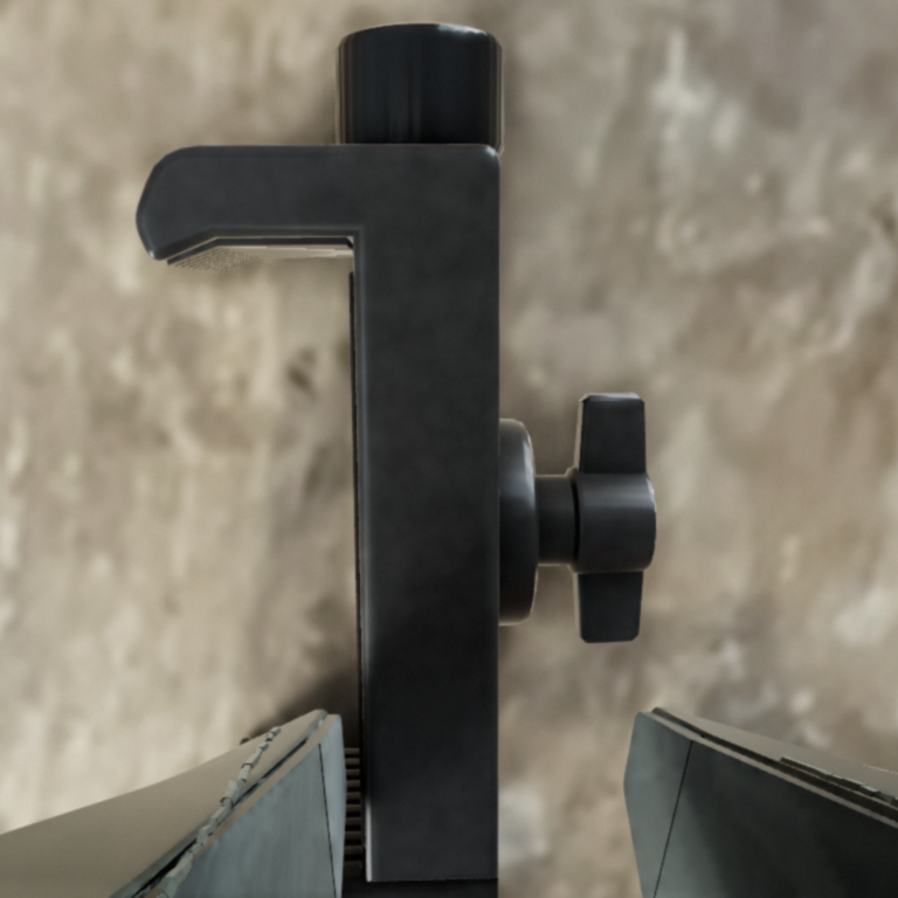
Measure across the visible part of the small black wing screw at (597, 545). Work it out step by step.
True span ≈ 2.8 cm
Opposite edges: (593, 392), (600, 642)
Span in the image = √((600 - 593)² + (642 - 392)²) = 250 px
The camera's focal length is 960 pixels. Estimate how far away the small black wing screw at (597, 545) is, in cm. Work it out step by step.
Distance = focal length × true span / span in the image = 960 × 2.8 / 250 = 10.8 cm
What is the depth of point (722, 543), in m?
0.124
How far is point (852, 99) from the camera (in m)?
0.115
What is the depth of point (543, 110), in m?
0.113
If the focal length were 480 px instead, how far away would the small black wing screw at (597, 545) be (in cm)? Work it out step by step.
Distance = focal length × true span / span in the image = 480 × 2.8 / 250 = 5.4 cm
